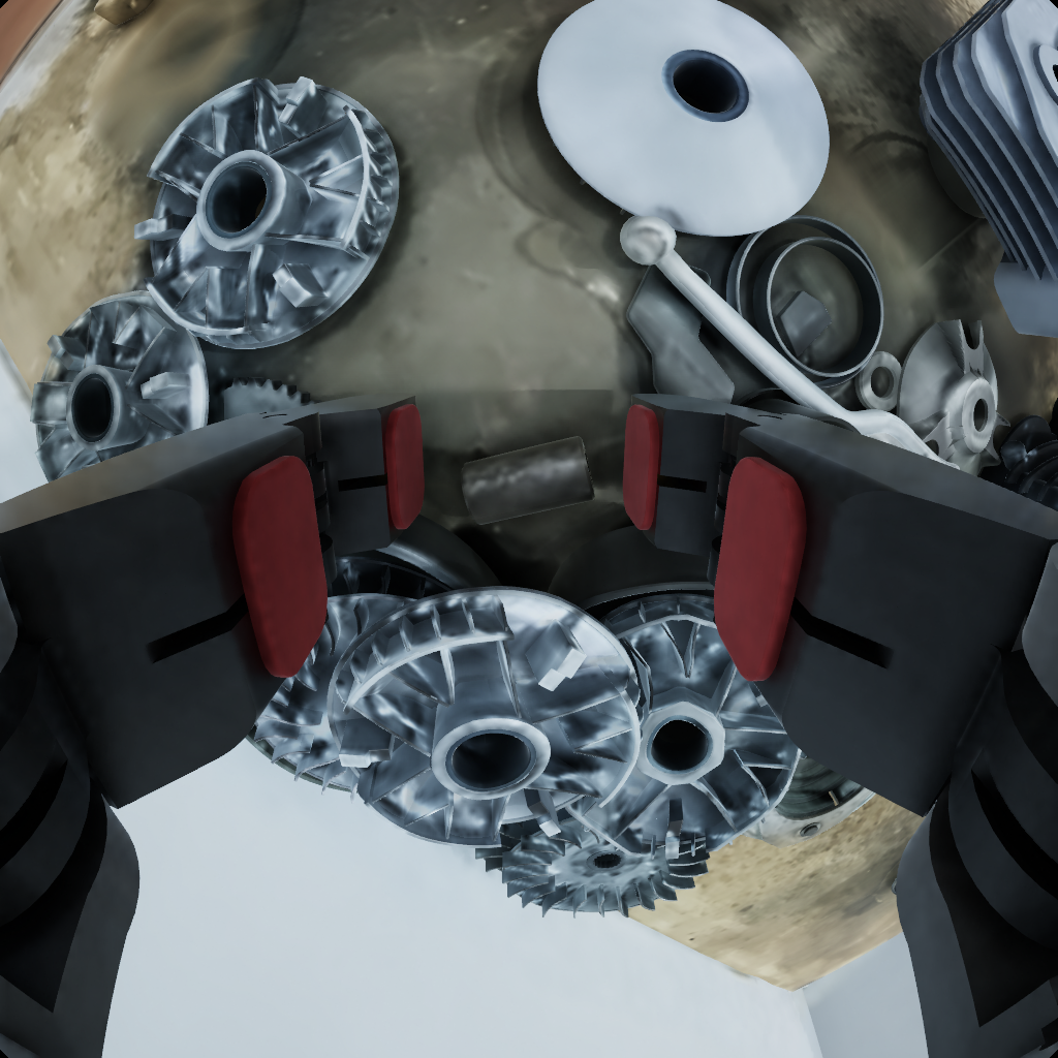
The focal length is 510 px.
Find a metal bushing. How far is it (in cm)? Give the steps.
Location: (519, 479)
Edge pixels: (464, 495), (588, 467)
Apparent size = √((588 - 464)² + (495 - 467)²) = 127 px
Actual size ≈ 4.5 cm
Distance = focal length · actual size / apparent size = 510 · 4.5 / 127 = 18.1 cm
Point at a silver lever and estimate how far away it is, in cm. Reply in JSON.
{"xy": [636, 243], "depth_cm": 14.5}
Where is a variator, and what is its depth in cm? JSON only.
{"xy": [228, 268], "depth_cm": 15.0}
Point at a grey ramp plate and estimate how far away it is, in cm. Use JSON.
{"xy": [941, 397], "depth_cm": 16.5}
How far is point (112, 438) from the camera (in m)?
0.158
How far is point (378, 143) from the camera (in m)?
0.139
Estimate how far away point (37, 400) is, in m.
0.153
